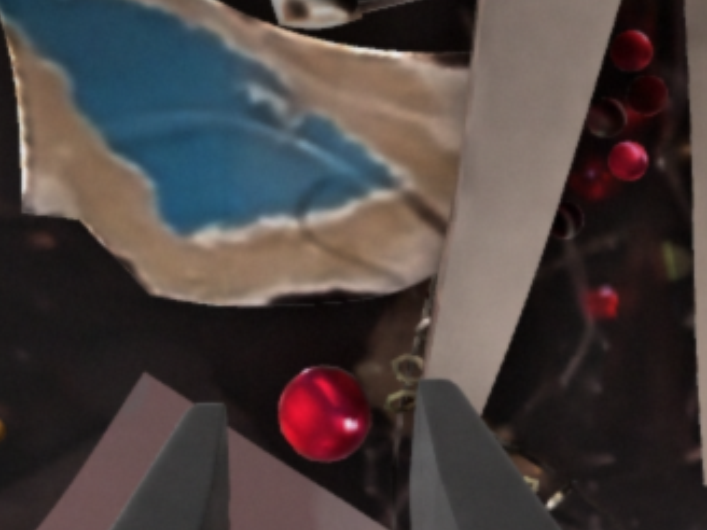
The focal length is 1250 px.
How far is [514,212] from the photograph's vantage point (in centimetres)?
11.0

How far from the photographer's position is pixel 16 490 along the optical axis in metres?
0.137

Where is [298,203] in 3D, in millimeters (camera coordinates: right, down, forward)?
(-5, -6, 114)

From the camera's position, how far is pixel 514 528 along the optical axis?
0.274 ft

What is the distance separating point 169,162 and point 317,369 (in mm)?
26

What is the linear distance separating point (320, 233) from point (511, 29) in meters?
0.028

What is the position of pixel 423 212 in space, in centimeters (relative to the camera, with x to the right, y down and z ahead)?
(0.6, -0.5, 11.4)

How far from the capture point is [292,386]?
0.123m

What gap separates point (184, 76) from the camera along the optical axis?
10.6 cm

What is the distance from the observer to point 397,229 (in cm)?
11.5

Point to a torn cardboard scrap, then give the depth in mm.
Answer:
[188, 141], 110 mm

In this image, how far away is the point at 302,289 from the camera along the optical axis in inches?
4.69

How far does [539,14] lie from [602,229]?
0.092 ft

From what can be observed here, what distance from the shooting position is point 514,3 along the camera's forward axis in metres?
0.098
